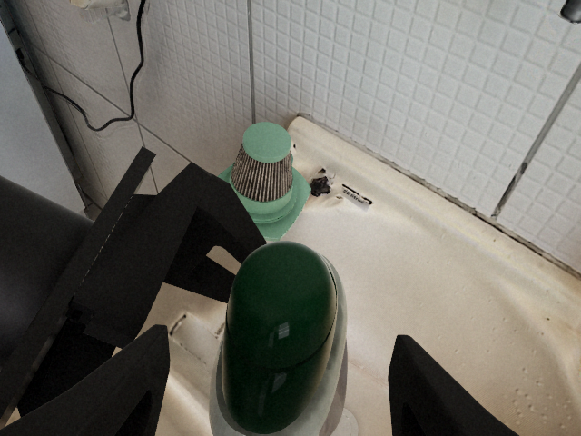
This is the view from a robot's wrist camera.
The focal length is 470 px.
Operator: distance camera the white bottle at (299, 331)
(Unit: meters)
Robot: 0.120
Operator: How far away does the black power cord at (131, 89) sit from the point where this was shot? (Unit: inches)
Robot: 32.4
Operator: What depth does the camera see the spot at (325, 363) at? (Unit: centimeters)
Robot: 13.7
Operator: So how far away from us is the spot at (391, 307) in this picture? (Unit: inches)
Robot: 23.9
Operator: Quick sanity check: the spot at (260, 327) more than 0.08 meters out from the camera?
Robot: yes
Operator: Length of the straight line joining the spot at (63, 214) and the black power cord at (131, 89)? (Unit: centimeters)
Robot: 73.2
